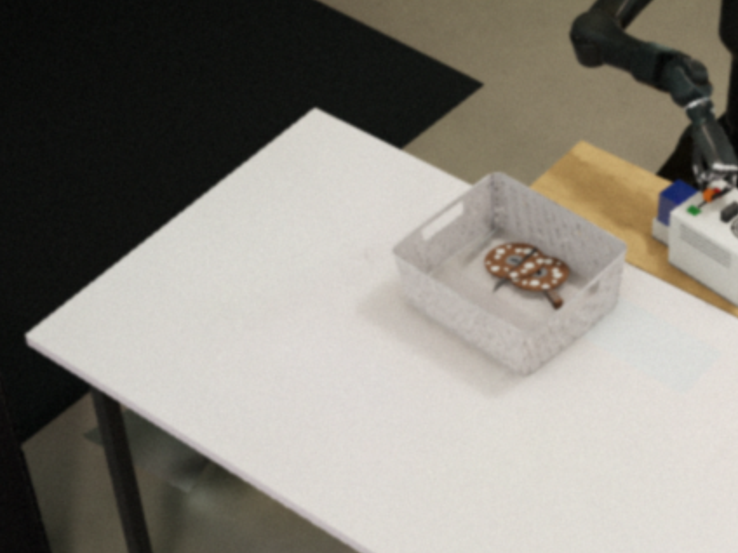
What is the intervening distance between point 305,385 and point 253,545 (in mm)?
817

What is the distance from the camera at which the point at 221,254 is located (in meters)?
3.824

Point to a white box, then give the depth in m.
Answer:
(728,225), 3.605 m

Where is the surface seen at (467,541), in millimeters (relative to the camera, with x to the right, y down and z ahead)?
(161, 435, 3295)

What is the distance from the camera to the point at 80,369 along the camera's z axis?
3.632 meters

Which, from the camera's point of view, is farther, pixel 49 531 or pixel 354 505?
pixel 49 531

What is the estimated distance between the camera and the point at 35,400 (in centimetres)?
461.3

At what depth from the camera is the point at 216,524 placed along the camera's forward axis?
4.328 metres

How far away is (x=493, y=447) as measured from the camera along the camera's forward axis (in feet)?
11.272

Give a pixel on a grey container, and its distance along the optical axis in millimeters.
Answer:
[514,331], 3460 millimeters

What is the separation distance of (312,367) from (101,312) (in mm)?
425

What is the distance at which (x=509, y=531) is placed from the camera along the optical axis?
3304 millimetres

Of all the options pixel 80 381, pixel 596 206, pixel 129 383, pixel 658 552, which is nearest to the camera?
pixel 658 552

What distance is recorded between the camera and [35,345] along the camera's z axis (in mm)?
3697

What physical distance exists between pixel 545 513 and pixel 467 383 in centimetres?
32.4

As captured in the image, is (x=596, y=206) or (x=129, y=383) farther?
(x=596, y=206)

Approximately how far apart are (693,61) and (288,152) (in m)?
0.868

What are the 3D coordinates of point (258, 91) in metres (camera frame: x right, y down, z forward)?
(-0.294, -0.494, 5.369)

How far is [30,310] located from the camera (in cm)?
482.5
